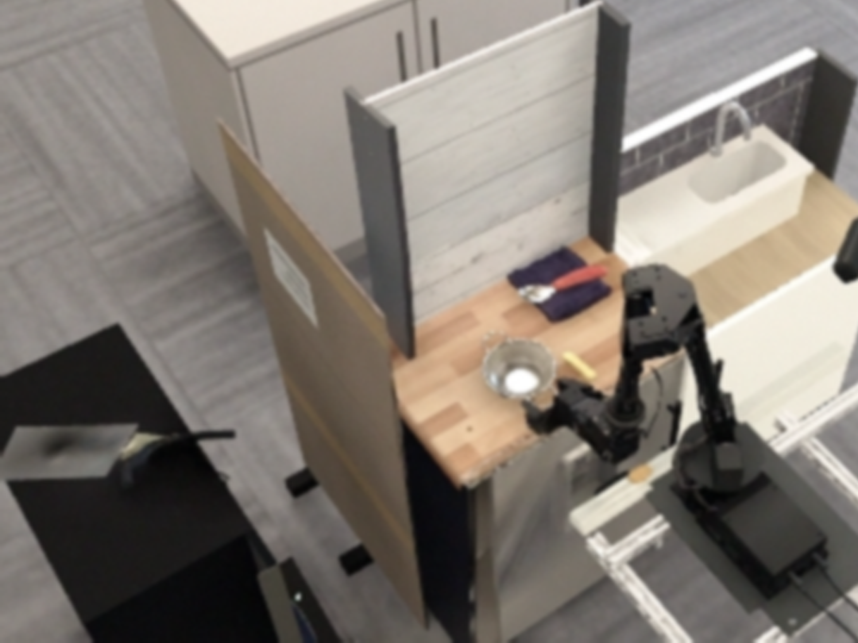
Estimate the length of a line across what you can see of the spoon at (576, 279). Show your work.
Actual size ≈ 12.9 cm
Endpoints: (522, 297), (607, 270)
Size in the image = √((607 − 522)² + (297 − 270)²) = 89 px
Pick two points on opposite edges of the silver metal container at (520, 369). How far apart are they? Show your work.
Actual size ≈ 9.5 cm
Endpoints: (484, 358), (552, 379)
Size in the image = √((552 − 484)² + (379 − 358)²) = 71 px
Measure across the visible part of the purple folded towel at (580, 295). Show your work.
Actual size ≈ 10.1 cm
Endpoints: (544, 314), (606, 283)
Size in the image = √((606 − 544)² + (314 − 283)²) = 69 px
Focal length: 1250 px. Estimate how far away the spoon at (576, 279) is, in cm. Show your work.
Depth = focal length × actual size ÷ size in the image = 1250 × 12.9 ÷ 89 = 181.2 cm
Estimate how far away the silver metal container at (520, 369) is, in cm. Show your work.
Depth = focal length × actual size ÷ size in the image = 1250 × 9.5 ÷ 71 = 167.3 cm
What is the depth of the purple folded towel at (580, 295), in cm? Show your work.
Depth = focal length × actual size ÷ size in the image = 1250 × 10.1 ÷ 69 = 183.0 cm
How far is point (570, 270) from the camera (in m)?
1.787
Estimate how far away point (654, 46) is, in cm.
310.6
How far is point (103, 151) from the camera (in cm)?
277.4
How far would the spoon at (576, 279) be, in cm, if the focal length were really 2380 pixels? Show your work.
Depth = focal length × actual size ÷ size in the image = 2380 × 12.9 ÷ 89 = 345.0 cm
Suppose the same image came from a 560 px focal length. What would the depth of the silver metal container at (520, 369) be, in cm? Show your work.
Depth = focal length × actual size ÷ size in the image = 560 × 9.5 ÷ 71 = 74.9 cm
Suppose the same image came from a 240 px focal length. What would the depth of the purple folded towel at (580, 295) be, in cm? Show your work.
Depth = focal length × actual size ÷ size in the image = 240 × 10.1 ÷ 69 = 35.1 cm
